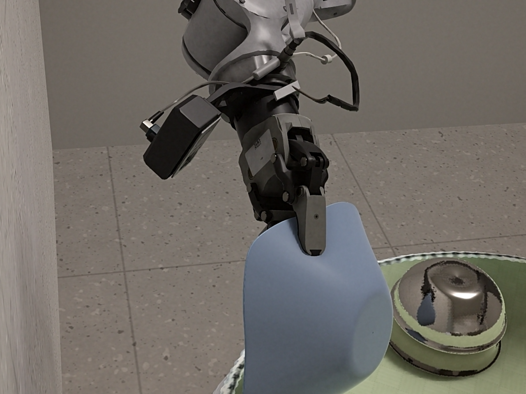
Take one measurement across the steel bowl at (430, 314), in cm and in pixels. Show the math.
Actual size ≈ 10.0 cm
Edges: (442, 257), (454, 353)
Apparent size = √((454 - 442)² + (353 - 257)²) = 97 px
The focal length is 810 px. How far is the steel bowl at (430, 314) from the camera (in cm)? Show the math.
Distance from the camera = focal length × actual size / apparent size = 810 × 10.0 / 97 = 83.5 cm
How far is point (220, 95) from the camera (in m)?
0.652
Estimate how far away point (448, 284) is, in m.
0.801
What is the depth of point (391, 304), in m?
0.687
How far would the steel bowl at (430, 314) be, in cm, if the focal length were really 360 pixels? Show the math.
Distance from the camera = focal length × actual size / apparent size = 360 × 10.0 / 97 = 37.1 cm
